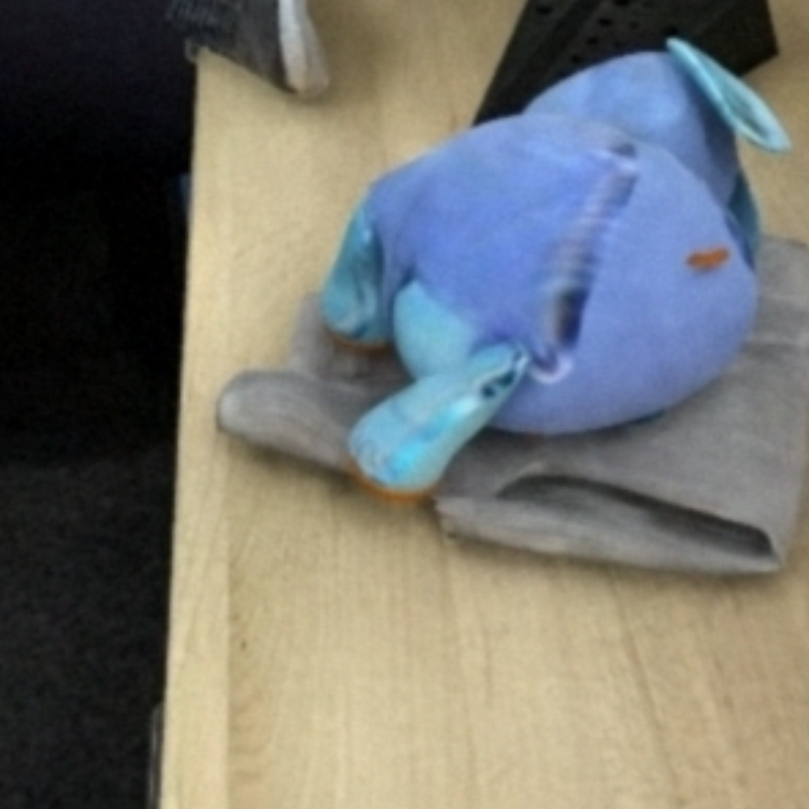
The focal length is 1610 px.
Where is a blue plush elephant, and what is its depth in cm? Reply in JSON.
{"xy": [583, 304], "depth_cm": 56.0}
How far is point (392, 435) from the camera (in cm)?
59.5
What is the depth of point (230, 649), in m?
0.604
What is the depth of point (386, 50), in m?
0.997
